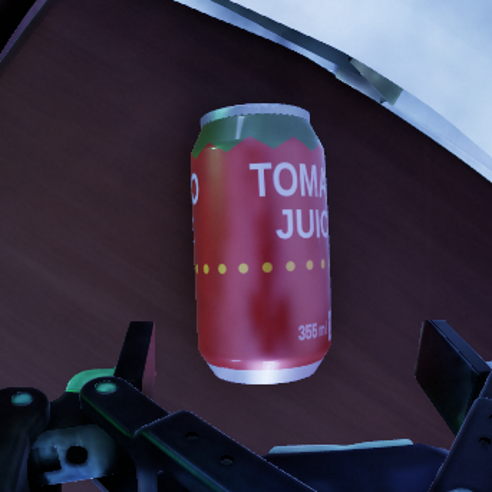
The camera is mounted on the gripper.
i wonder if the red juice can is wider than 10 centimeters
Reply YES or NO.
Answer:
NO
what depth is the red juice can at
Answer:
22.4 centimeters from the camera.
how long the red juice can in real life
Answer:
12.5 centimeters end to end.
